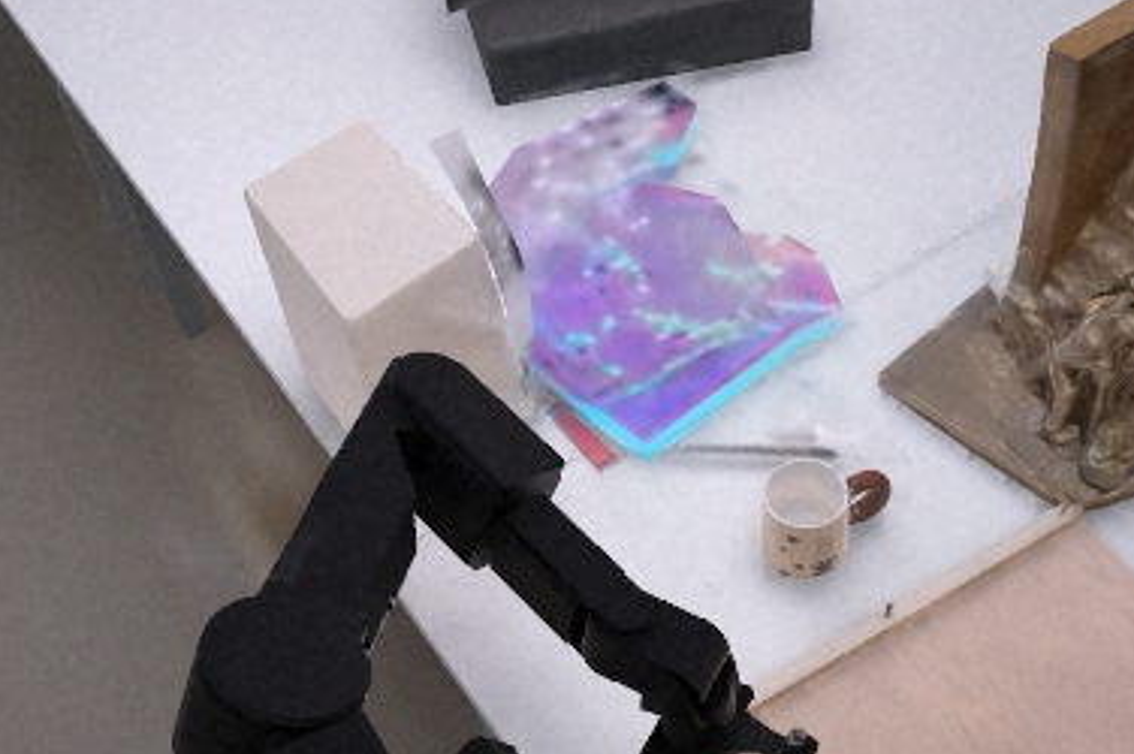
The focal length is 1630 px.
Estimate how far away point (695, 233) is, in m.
1.872
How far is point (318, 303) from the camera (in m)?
1.578
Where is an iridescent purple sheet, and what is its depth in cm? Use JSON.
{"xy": [637, 339], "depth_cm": 179.5}
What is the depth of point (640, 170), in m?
1.941
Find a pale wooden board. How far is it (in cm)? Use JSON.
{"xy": [1057, 728], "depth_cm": 151.2}
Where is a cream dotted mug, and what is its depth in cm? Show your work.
Pixel: (815, 505)
Edges: (811, 578), (832, 465)
Size in pixels = √((832 − 811)² + (578 − 465)²) = 115 px
Physical size ≈ 11.5 cm
Depth = focal length × physical size / size in pixels = 1630 × 11.5 / 115 = 163.0 cm
